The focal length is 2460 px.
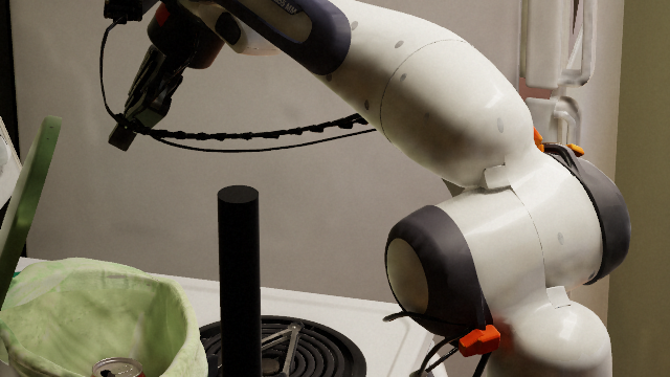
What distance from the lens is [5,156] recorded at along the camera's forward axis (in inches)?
120.03

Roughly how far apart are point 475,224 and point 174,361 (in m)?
0.590

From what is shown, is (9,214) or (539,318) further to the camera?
(9,214)

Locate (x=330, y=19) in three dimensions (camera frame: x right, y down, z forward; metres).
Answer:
(-0.004, -0.146, 2.135)

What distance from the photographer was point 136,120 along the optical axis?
233.7cm

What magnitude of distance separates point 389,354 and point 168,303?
383mm

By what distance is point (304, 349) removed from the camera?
2970 mm

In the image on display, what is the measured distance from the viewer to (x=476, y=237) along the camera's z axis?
203.1 cm

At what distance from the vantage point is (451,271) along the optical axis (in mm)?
2017

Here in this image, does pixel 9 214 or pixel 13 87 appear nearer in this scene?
pixel 9 214

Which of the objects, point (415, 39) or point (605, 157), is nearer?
point (415, 39)

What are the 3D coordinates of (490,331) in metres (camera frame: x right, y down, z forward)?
(0.128, 0.118, 2.034)

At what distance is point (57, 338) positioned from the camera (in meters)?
2.700

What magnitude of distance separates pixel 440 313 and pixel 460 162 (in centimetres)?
12.8

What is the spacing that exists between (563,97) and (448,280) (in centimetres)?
119.0

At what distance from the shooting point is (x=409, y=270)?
203.3 centimetres

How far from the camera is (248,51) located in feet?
7.788
